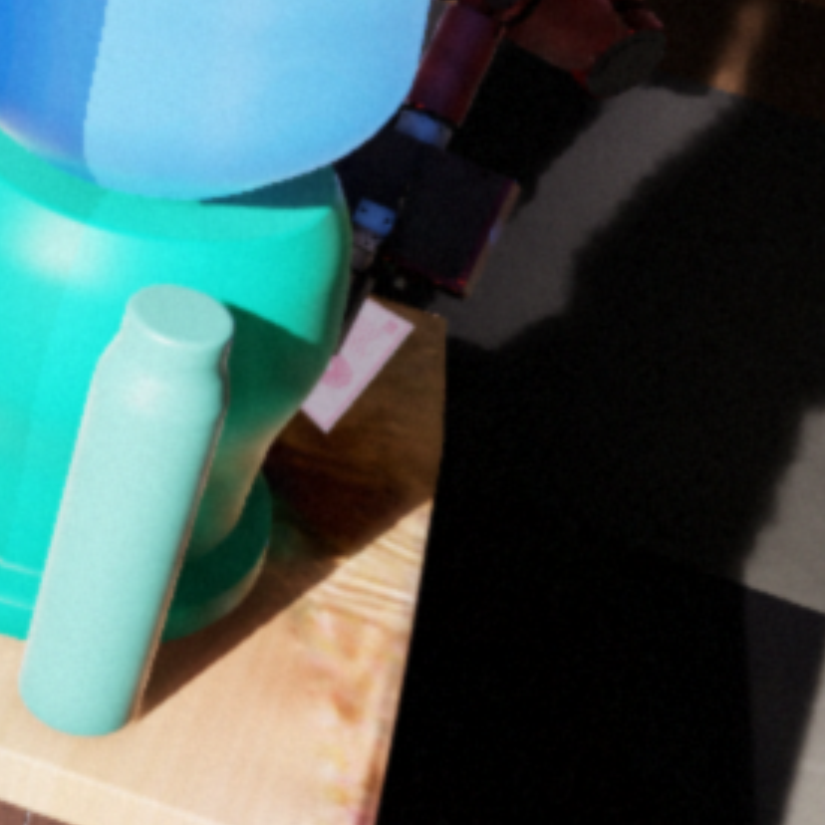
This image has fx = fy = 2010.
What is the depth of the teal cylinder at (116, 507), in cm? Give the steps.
Physical size ≈ 6.3 cm
Endpoints: (66, 493), (191, 529)
Size in the image = sqrt((191 - 66)^2 + (529 - 493)^2) = 130 px
Distance = focal length * physical size / size in the image = 2010 * 6.3 / 130 = 97.4 cm
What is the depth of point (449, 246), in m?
1.348
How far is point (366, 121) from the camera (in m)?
0.966
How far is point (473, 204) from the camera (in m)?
1.345
